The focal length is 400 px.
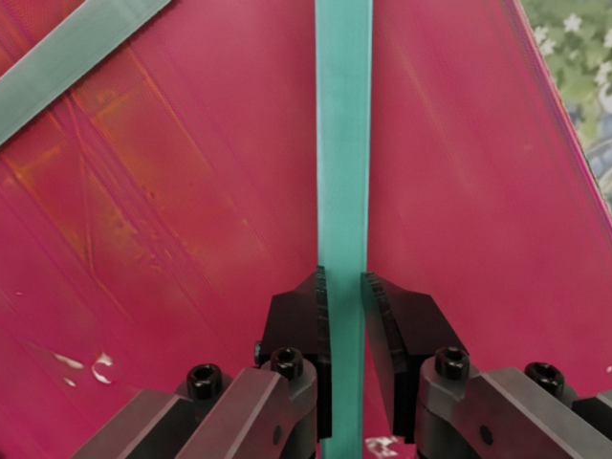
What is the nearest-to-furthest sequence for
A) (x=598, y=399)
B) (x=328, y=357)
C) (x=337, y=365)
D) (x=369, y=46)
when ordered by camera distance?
(x=598, y=399)
(x=328, y=357)
(x=369, y=46)
(x=337, y=365)

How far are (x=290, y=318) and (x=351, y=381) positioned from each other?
67 mm

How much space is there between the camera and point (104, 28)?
0.471 feet

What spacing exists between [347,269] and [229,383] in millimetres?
73

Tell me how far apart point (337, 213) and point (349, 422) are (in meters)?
0.08

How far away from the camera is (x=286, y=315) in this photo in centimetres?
8.9

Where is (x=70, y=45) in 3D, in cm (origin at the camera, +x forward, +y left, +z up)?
(14.6, 8.5, 6.6)

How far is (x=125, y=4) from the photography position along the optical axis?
0.14 metres

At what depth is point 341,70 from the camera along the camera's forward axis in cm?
11.5

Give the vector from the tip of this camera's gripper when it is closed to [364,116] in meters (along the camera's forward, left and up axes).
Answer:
(-0.017, -0.005, 0.050)

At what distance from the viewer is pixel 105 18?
0.14 metres

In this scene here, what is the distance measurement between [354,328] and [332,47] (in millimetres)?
89

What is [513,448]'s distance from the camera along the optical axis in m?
0.05

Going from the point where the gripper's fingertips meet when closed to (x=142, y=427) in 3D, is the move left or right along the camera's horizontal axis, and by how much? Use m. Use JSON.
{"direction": "left", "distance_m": 0.031}

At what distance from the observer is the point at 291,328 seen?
83 millimetres

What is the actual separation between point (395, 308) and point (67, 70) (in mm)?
144

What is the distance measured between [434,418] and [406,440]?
1.6 cm

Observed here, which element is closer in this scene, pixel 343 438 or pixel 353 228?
pixel 353 228

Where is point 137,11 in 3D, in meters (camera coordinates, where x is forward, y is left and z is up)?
(0.142, 0.059, 0.077)

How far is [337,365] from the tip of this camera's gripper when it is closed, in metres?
0.03

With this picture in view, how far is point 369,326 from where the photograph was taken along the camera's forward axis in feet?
0.36

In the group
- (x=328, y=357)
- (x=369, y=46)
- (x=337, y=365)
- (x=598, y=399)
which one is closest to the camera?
(x=598, y=399)

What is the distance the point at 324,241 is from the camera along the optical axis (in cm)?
12.9

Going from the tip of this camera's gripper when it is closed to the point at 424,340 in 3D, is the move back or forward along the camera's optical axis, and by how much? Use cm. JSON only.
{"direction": "back", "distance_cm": 5.7}

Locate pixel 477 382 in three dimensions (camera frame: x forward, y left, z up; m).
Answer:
(0.055, -0.024, -0.021)

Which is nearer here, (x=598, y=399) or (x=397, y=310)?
(x=598, y=399)

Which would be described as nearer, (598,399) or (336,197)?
(598,399)
